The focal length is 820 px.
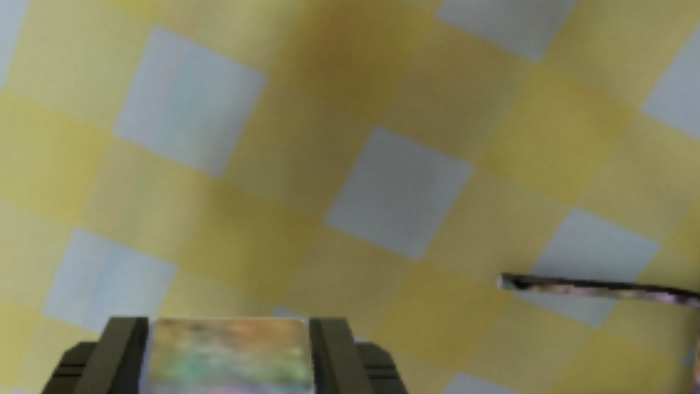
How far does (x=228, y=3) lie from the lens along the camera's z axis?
17.5cm

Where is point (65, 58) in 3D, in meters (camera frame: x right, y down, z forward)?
(-0.063, -0.031, 0.176)

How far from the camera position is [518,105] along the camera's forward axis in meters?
0.193

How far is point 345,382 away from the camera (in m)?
0.124

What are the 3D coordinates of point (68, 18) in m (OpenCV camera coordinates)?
(-0.061, -0.039, 0.172)

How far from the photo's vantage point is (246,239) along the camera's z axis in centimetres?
20.1

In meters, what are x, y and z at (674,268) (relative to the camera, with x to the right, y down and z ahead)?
(0.081, 0.018, 0.218)

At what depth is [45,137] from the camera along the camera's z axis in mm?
184

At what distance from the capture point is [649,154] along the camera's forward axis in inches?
7.96

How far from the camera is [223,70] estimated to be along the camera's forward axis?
18.1cm

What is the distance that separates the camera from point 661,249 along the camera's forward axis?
0.704 ft

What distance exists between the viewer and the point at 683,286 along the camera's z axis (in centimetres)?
22.1
